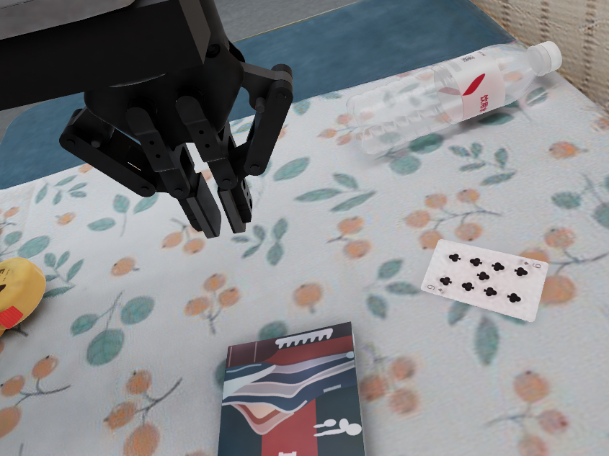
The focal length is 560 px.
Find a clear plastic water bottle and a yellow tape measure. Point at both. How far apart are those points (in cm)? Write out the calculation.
Clear plastic water bottle: at (442, 88), depth ≈ 54.7 cm
Yellow tape measure: at (4, 298), depth ≈ 49.9 cm
Difference in the image plane ≈ 45.0 cm
Depth difference = 54.7 − 49.9 = 4.8 cm
Total distance = √(difference in the image plane² + depth difference²) = √(45.0² + 4.8²) = 45.3 cm
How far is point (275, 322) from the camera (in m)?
0.453
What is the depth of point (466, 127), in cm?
57.9
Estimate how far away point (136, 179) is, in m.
0.311
